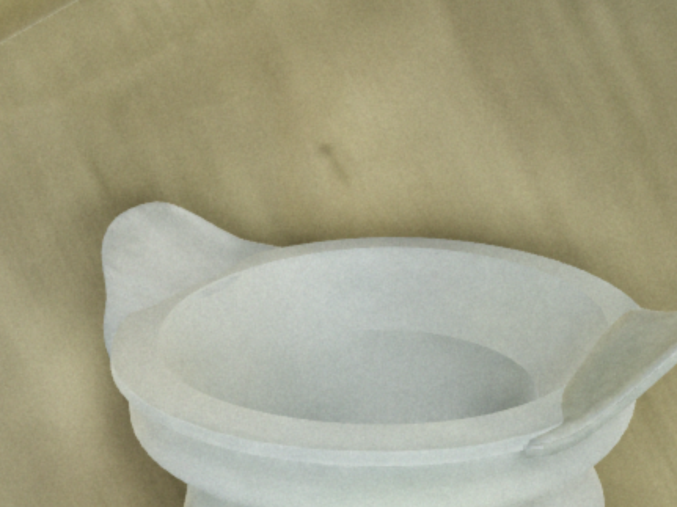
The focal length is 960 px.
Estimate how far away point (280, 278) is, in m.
0.16
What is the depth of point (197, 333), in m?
0.14
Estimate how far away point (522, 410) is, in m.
0.11
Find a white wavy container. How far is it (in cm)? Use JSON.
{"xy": [338, 448], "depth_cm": 10.2}
